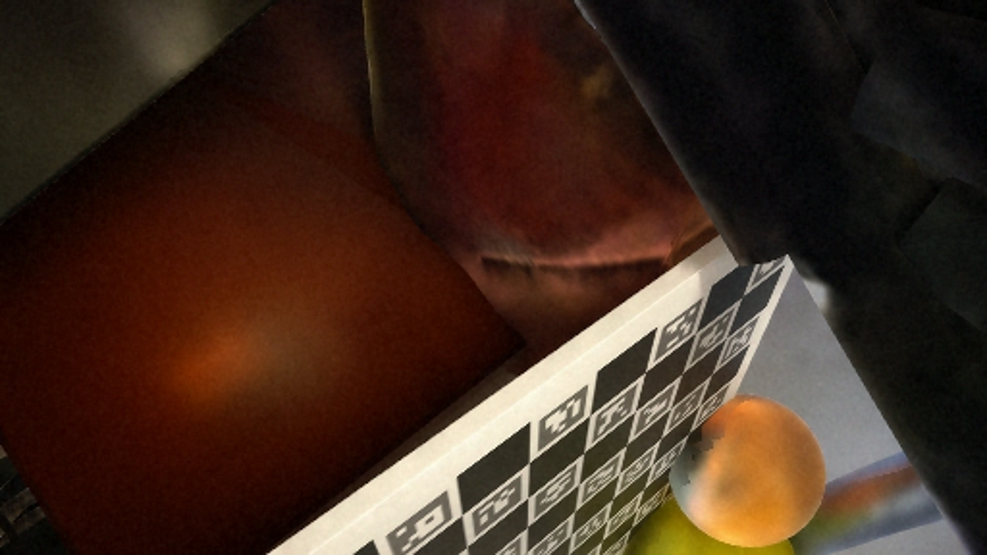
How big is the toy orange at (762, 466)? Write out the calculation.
Real size ≈ 5.7 cm
Edges: (700, 529), (805, 424)
Apparent size = √((805 - 700)² + (529 - 424)²) = 148 px
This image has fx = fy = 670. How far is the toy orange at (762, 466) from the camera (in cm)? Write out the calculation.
Distance = focal length · real size / apparent size = 670 · 5.7 / 148 = 25.8 cm
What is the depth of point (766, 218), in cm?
12.9
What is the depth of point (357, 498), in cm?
12.4
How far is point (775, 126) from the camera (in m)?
0.12
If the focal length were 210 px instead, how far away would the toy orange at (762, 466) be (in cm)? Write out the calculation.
Distance = focal length · real size / apparent size = 210 · 5.7 / 148 = 8.1 cm
